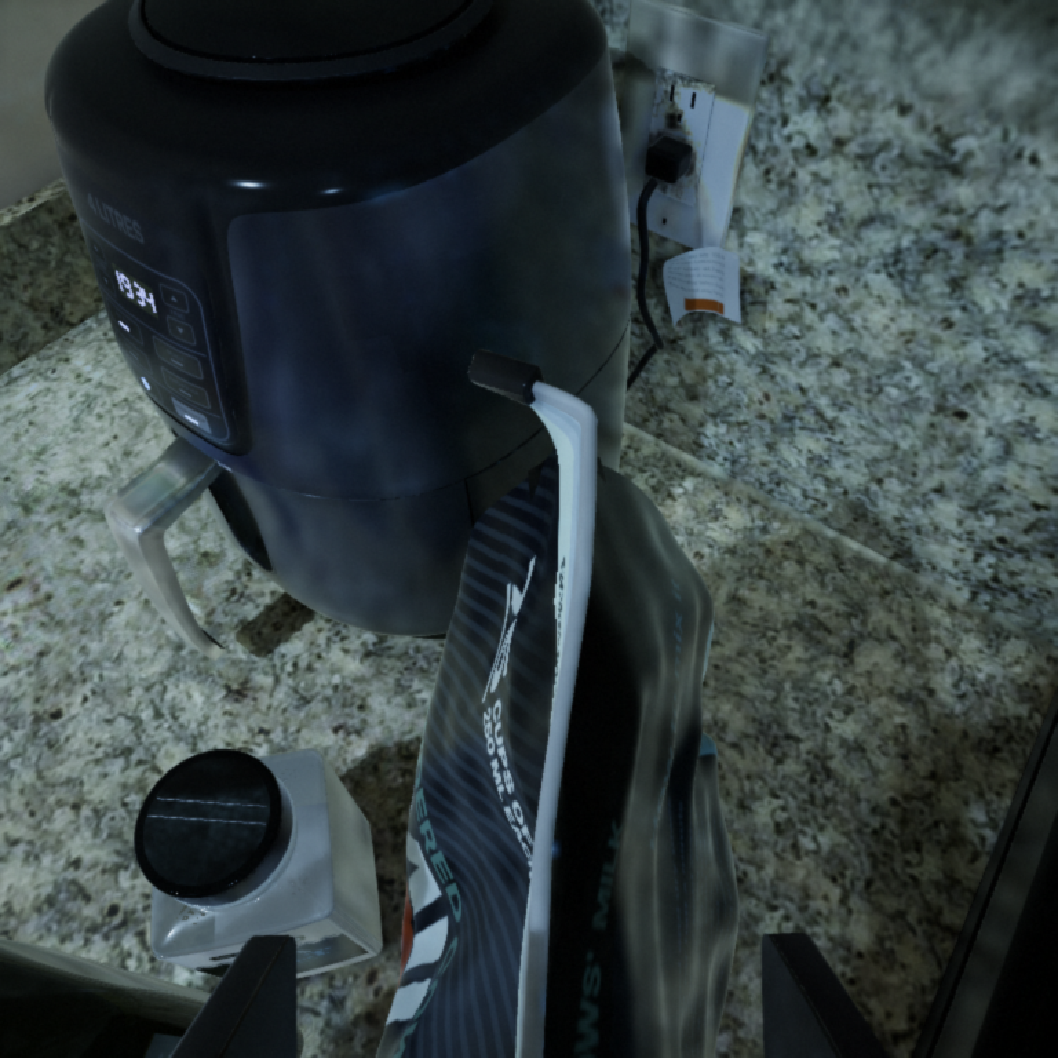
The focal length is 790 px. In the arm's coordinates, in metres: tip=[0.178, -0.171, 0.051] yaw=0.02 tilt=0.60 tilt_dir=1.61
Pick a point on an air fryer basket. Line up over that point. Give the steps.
Air fryer basket: pixel (379, 553)
Spot straight below the gripper: (529, 977)
Offset right in the image ≈ -0.081 m
Offset up in the image ≈ 0.212 m
Image right, in the arm's axes = (cos(yaw), sin(yaw)) = (cos(0.02), sin(0.02)) = (1.000, 0.020)
Image up, in the arm's axes = (-sin(yaw), cos(yaw)) = (-0.020, 1.000)
Move = offset right × image right + offset up × image up = -0.081 × (1.000, 0.020) + 0.212 × (-0.020, 1.000) = (-0.085, 0.210) m
Goal = tip + move = (0.178, -0.171) + (-0.085, 0.210) = (0.093, 0.039) m
Distance to move = √((-0.085)² + 0.210²) = 0.227 m
Lined up before moving (within 0.02 m)? 0.227 ≥ 0.02, so no
